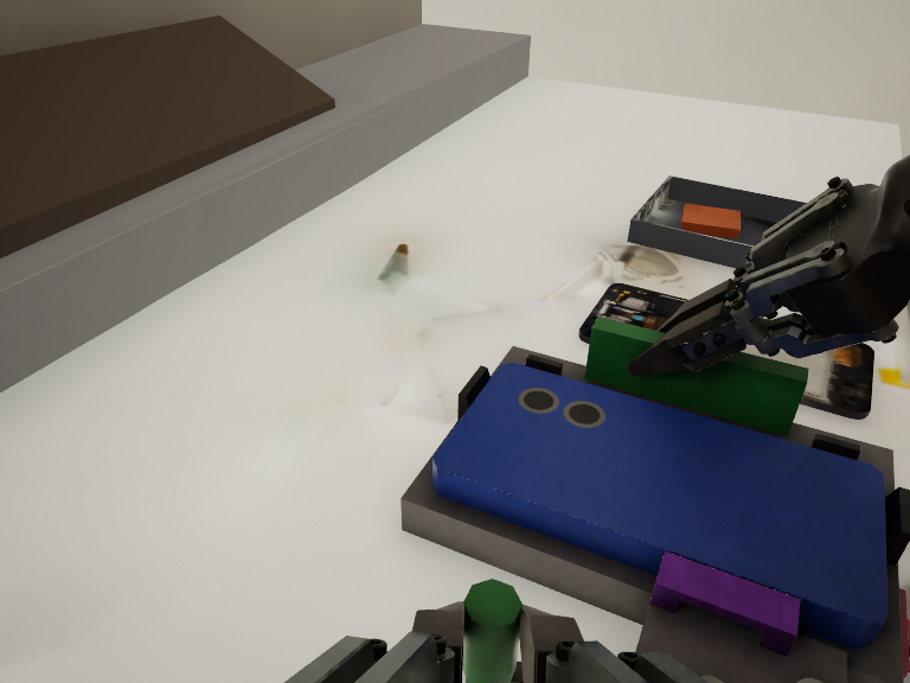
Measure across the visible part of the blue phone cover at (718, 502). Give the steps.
True span ≈ 17.1 cm
Endpoints: (467, 410), (886, 565)
Span in pixels = √((886 - 467)² + (565 - 410)²) = 447 px
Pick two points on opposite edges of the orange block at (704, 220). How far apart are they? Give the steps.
True span ≈ 4.4 cm
Endpoints: (682, 217), (740, 225)
Span in pixels = √((740 - 682)² + (225 - 217)²) = 59 px
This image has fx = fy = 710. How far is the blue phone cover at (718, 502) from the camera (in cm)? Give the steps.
Depth = focal length · true span / span in pixels = 710 · 17.1 / 447 = 27.2 cm
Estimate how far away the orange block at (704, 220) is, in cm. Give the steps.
Depth = focal length · true span / span in pixels = 710 · 4.4 / 59 = 52.9 cm
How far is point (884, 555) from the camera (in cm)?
26.0
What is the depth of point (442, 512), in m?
0.30
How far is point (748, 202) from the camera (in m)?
0.59
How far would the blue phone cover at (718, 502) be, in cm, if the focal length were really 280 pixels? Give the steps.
Depth = focal length · true span / span in pixels = 280 · 17.1 / 447 = 10.7 cm
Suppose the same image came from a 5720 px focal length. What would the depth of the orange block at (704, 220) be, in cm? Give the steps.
Depth = focal length · true span / span in pixels = 5720 · 4.4 / 59 = 426.6 cm
